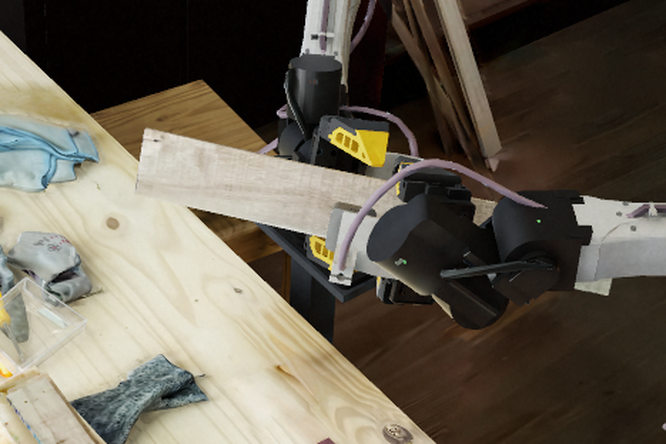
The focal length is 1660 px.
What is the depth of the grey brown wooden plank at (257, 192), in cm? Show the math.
Physical span ≈ 7.0 cm
Edge pixels: (251, 221), (266, 154)
Span in the image = √((266 − 251)² + (221 − 154)²) = 69 px
Distance = focal length × physical span / span in the image = 1660 × 7.0 / 69 = 168.4 cm
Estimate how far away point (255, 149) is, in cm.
278.3
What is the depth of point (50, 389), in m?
1.756
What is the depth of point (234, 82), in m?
3.461
